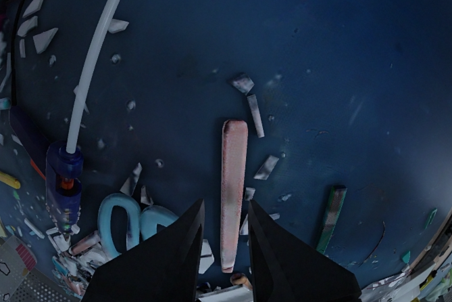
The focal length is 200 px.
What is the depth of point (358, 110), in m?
0.110
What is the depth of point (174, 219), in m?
0.129
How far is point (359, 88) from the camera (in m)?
0.106
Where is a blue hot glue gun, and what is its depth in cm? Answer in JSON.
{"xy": [38, 149], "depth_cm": 10.5}
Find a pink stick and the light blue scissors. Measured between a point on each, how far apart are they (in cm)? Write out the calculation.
Pink stick: pixel (228, 248), depth ≈ 13.7 cm
Light blue scissors: pixel (137, 221), depth ≈ 13.0 cm
Gap across the image ≈ 7.2 cm
Depth gap = 13.7 − 13.0 = 0.7 cm
Total distance = √(gap across the image² + depth gap²) = √(7.2² + 0.7²) = 7.2 cm
